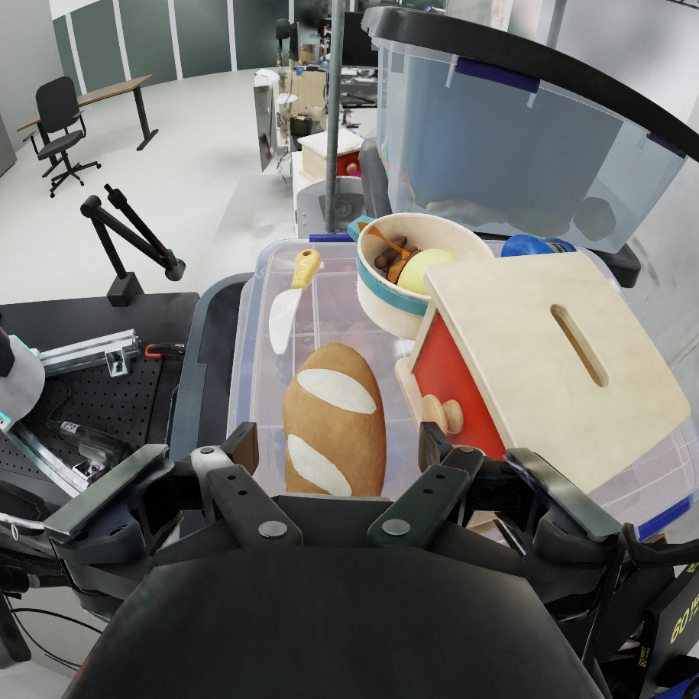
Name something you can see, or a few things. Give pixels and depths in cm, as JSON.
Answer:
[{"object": "dark lid", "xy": [599, 92], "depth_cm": 25.5}]

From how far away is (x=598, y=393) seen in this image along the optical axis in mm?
153

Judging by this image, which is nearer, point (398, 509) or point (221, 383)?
point (398, 509)

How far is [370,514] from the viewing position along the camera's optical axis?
3.24 inches

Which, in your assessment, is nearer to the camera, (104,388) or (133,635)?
(133,635)

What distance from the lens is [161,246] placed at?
24.66 inches

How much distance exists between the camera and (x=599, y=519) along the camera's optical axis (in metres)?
0.063

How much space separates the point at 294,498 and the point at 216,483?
0.021 meters

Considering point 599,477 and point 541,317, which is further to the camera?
point 541,317

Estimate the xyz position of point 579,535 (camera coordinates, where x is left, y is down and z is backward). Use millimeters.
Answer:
(-55, 45, -63)

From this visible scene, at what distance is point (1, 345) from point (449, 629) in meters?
0.695

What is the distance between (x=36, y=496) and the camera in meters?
0.342

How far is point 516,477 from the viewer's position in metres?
0.104

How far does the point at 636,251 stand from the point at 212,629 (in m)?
1.431

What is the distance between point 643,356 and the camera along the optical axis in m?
0.170

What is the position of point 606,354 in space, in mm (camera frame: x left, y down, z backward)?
(-151, 5, -168)

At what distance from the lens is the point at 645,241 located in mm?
879
